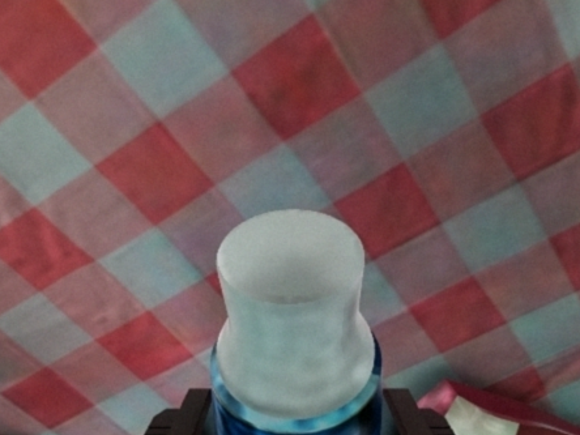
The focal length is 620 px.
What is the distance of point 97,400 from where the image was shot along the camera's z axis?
0.29 m

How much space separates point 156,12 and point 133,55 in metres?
0.02

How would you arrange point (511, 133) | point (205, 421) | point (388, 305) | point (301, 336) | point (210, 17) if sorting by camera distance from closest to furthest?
point (301, 336)
point (205, 421)
point (210, 17)
point (511, 133)
point (388, 305)

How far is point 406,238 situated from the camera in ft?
0.78

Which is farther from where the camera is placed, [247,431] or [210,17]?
[210,17]

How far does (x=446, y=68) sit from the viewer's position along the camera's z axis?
0.662 ft

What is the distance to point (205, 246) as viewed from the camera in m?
0.24

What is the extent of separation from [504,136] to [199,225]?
11.4 centimetres

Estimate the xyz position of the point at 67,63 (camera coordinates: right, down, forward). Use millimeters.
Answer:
(-72, -50, 201)

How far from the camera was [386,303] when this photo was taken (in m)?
0.26

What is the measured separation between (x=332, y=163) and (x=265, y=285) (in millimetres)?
122

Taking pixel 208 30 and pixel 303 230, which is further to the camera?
pixel 208 30

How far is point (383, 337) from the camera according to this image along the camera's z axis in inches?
10.43

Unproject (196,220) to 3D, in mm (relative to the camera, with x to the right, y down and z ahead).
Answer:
(-35, 1, 233)

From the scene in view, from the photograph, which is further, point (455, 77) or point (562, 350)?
point (562, 350)

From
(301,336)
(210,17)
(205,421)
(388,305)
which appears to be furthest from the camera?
(388,305)

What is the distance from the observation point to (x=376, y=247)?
24.0 cm

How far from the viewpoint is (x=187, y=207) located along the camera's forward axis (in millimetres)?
230

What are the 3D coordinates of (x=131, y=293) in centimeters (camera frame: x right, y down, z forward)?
(-6.5, 3.1, 25.3)

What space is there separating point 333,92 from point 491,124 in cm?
5.5

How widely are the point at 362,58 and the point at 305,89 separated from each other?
0.02 metres

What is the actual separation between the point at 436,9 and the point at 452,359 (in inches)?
5.98

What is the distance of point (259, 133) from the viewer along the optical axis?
21.4 centimetres
